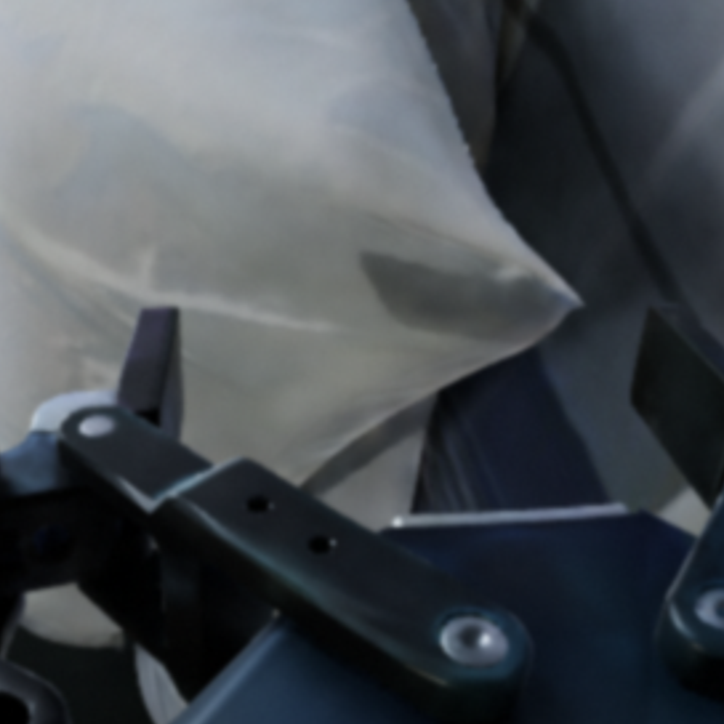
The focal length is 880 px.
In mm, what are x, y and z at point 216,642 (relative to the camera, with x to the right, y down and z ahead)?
(-16, 33, 98)

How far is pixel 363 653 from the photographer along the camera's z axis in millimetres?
76

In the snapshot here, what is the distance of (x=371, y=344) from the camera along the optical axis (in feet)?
0.700

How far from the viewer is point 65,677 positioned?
1.218m

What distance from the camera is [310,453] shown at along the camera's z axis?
1.005ft

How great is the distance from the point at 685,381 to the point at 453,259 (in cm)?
4.9

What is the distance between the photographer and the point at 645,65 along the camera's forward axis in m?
0.224

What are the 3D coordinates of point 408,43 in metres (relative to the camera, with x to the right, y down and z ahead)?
(0.011, -0.067, 0.176)

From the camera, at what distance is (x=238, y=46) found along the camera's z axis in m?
0.182

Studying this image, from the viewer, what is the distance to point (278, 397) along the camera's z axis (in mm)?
266

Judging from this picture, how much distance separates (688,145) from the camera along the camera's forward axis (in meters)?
0.217

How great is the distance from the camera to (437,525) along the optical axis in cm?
9.9

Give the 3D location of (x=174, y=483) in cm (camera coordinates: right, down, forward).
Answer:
(-2.1, 1.4, 9.8)
